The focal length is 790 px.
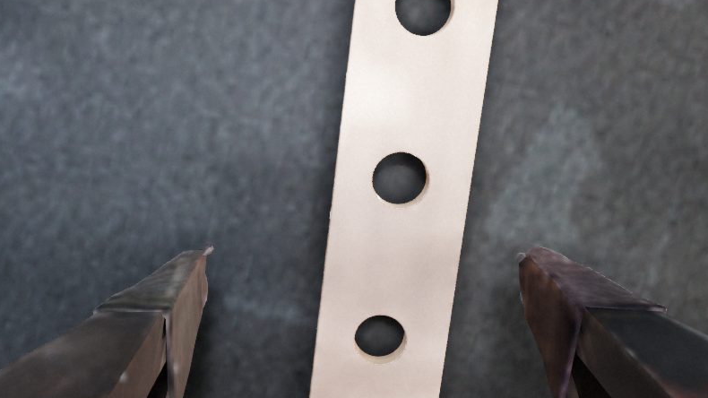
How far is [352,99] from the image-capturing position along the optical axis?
0.534 ft

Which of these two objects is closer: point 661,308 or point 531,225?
point 661,308

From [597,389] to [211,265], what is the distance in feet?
0.276

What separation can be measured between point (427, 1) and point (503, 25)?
0.017 metres

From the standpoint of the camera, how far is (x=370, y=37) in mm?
160

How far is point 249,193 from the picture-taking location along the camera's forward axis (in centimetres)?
17.2

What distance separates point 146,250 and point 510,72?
8.8 cm

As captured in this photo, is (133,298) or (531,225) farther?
(531,225)

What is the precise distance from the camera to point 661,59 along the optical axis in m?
0.169

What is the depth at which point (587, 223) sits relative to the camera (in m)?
0.176

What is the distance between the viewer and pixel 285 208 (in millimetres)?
173

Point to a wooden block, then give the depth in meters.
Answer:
(424, 83), 0.163 meters

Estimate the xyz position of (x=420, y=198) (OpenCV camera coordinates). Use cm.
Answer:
(1.4, 0.0, 16.8)

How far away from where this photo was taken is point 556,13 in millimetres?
167

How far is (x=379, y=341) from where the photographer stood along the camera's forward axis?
0.179 meters

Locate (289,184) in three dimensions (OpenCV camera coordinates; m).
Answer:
(-0.014, -0.003, 0.172)

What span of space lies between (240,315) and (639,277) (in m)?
0.089
